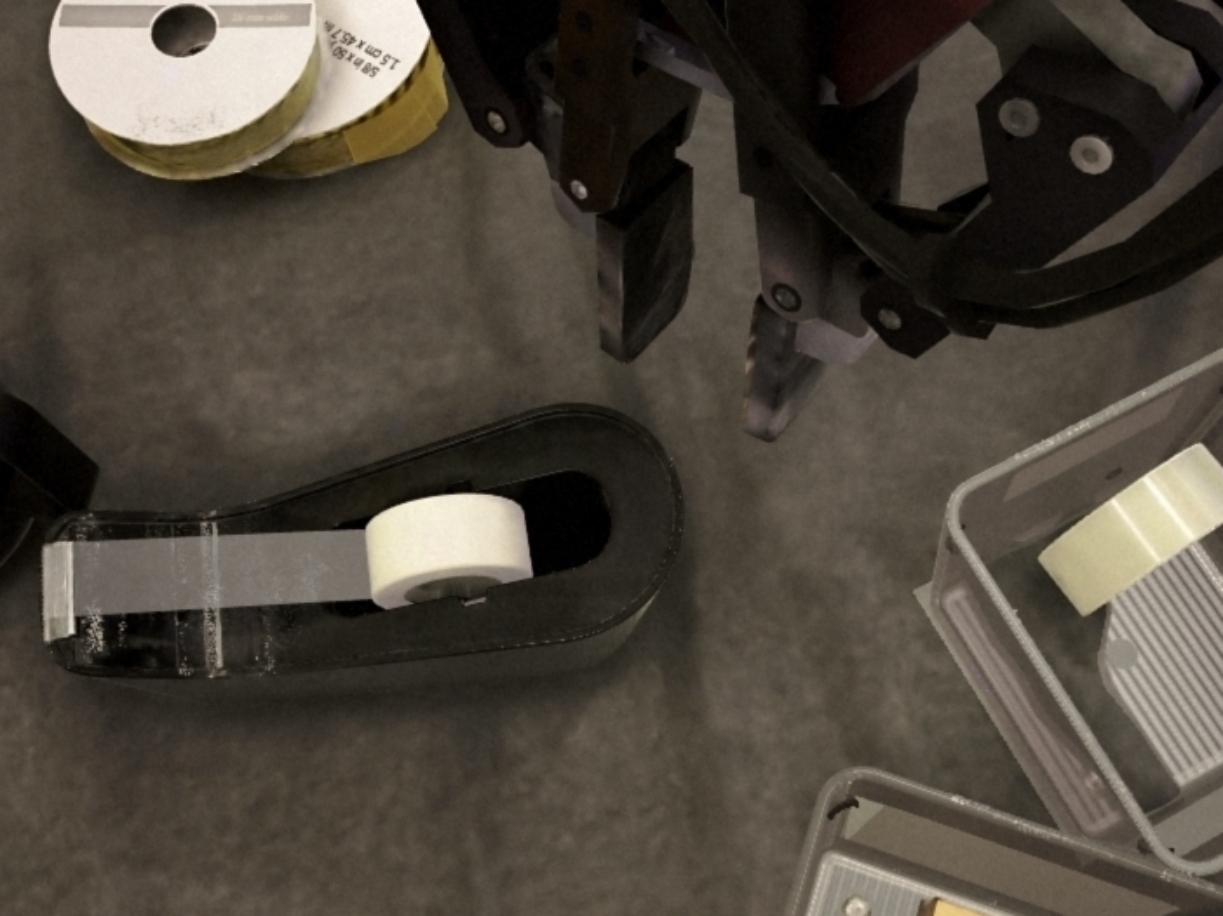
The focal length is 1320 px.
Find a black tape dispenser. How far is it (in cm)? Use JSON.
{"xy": [283, 573], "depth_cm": 33.7}
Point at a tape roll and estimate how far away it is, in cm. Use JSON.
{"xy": [1114, 556], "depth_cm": 33.8}
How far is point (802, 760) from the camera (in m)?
0.371
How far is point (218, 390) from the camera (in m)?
0.411
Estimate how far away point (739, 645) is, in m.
0.379
